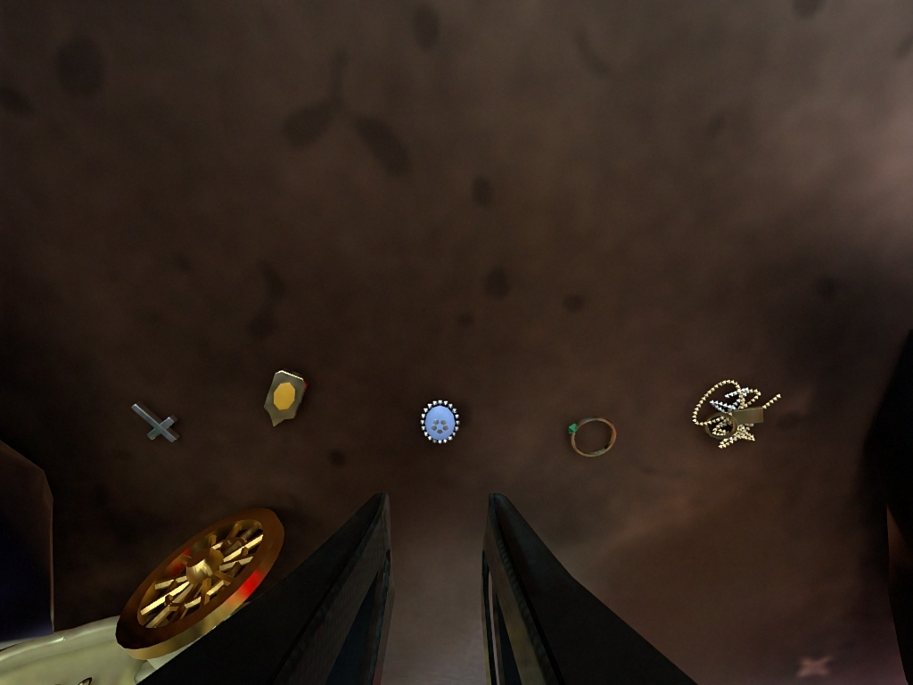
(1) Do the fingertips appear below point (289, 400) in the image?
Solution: Yes.
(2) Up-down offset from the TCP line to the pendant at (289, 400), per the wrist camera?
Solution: 0.3 cm up in the tool frame.
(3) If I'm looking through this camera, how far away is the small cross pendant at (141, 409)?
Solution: Its depth is about 14.0 cm.
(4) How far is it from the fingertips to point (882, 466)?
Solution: Roughly 18.8 cm.
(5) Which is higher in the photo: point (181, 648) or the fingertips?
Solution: In the photo, the fingertips appear higher than point (181, 648).
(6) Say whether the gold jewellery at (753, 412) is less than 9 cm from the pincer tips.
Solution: no
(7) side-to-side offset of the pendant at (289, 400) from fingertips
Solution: That's 5.8 cm left.
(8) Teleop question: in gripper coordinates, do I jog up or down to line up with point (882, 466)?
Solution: Move down.
